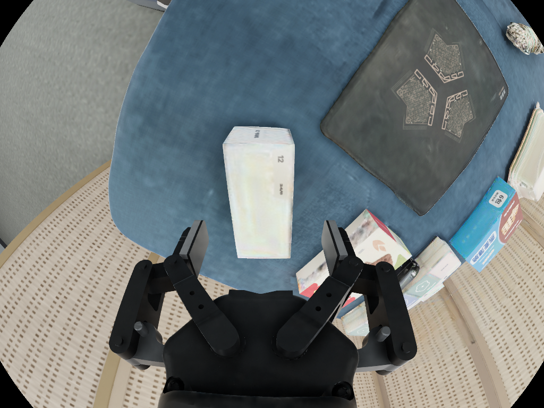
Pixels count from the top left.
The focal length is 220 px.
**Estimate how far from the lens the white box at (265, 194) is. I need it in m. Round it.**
0.19 metres

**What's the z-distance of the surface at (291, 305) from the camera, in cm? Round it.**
9 centimetres

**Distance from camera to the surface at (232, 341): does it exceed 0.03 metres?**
yes

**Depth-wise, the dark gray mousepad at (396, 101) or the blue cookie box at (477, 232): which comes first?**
the dark gray mousepad

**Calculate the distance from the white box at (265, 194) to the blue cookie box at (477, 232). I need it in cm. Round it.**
38 centimetres

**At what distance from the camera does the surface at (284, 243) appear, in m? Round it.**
0.22 metres

